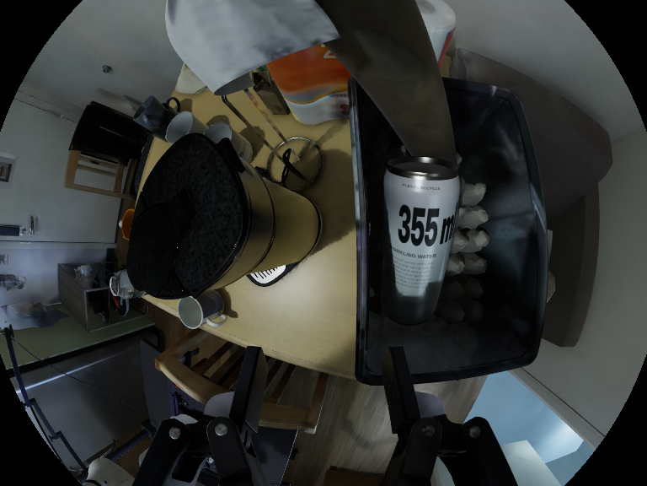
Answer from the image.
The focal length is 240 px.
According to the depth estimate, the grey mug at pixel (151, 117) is four hundred fifty-three millimetres from the camera.
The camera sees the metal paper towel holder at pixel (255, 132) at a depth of three hundred seventeen millimetres.
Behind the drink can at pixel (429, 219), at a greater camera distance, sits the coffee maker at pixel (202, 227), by fifty-three millimetres.
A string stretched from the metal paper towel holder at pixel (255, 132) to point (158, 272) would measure two hundred thirty-six millimetres.
